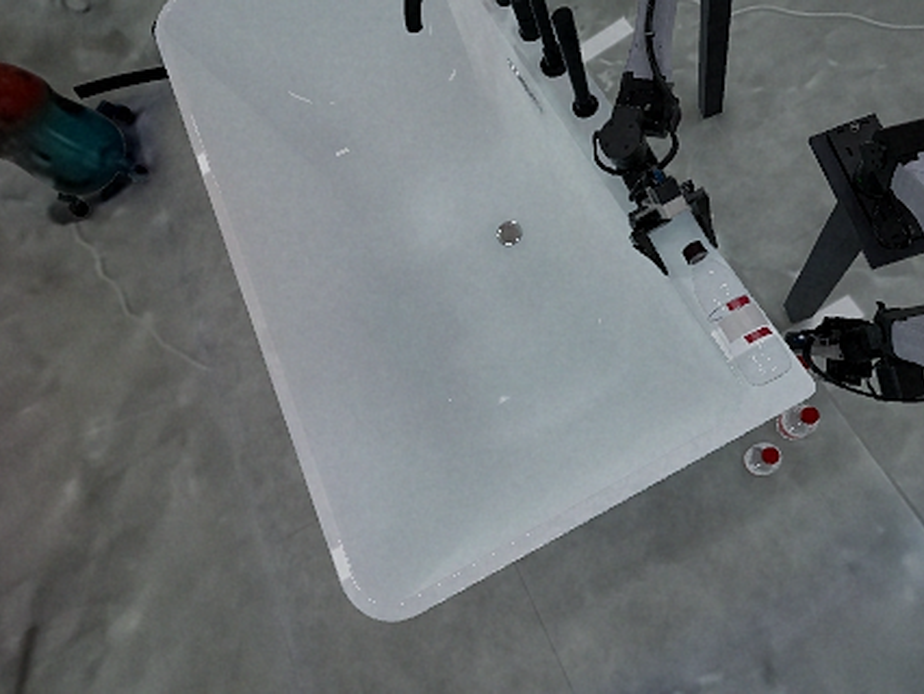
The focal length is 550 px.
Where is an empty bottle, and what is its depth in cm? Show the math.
Position in the image: (745, 328)
Edges: (691, 243), (774, 379)
Apparent span = √((774 - 691)² + (379 - 243)²) = 159 px
Physical span ≈ 22.2 cm
Depth = focal length · physical span / apparent span = 550 · 22.2 / 159 = 76.8 cm
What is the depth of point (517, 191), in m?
1.498
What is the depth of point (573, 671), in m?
1.254
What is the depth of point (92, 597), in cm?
162.9
